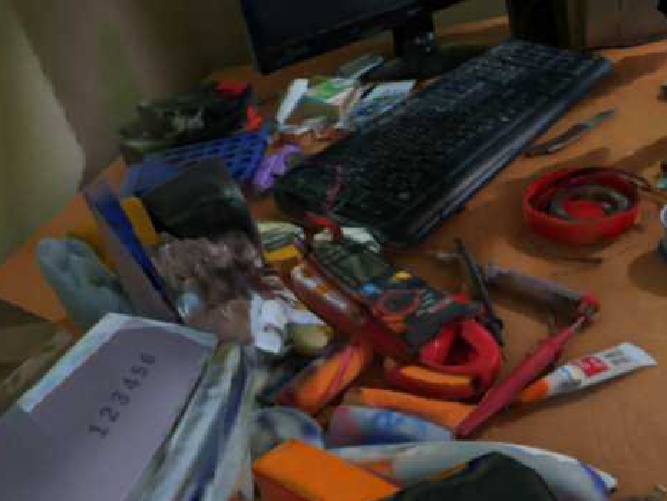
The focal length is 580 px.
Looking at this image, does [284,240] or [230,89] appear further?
[230,89]

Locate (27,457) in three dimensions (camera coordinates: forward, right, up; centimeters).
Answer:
(24.9, -12.4, -8.4)

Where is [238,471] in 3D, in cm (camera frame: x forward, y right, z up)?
(28.8, -4.5, -10.7)

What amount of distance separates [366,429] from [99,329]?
0.142 m

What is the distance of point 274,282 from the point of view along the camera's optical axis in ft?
1.372

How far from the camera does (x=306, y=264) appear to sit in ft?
1.375

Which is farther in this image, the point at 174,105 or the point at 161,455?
the point at 174,105

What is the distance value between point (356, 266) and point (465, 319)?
3.63 inches

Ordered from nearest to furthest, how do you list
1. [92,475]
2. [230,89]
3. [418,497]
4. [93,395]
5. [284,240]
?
1. [418,497]
2. [92,475]
3. [93,395]
4. [284,240]
5. [230,89]

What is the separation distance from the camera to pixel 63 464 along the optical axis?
0.810 feet

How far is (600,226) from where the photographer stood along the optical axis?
395 mm

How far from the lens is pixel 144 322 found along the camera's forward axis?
30.4cm

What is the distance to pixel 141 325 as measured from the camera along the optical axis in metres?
0.302

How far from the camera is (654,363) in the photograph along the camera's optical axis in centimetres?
30.2

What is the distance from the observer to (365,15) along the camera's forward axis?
30.45 inches

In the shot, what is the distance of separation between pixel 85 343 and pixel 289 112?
1.716ft

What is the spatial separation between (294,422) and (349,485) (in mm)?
58

